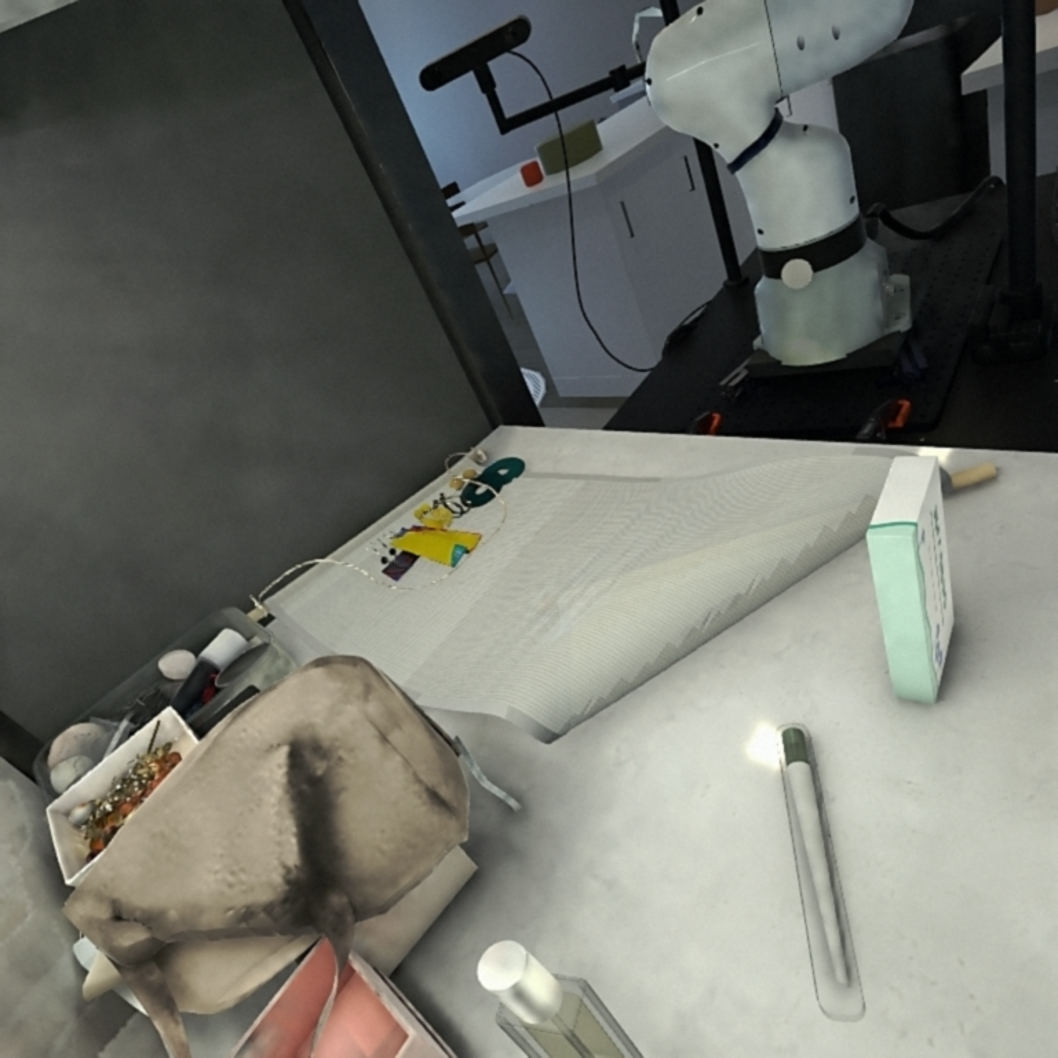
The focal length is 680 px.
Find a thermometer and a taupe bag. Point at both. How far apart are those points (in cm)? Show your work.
Thermometer: at (813, 868), depth ≈ 32.1 cm
Taupe bag: at (243, 880), depth ≈ 30.6 cm
Offset in the image plane ≈ 26.2 cm
Depth offset = 32.1 − 30.6 = 1.5 cm
Distance = √(offset in the image plane² + depth offset²) = √(26.2² + 1.5²) = 26.2 cm
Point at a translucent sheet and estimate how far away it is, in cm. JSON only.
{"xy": [557, 620], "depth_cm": 48.9}
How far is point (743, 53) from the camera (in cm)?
66.1
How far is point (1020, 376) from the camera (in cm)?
72.2
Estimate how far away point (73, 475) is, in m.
0.617
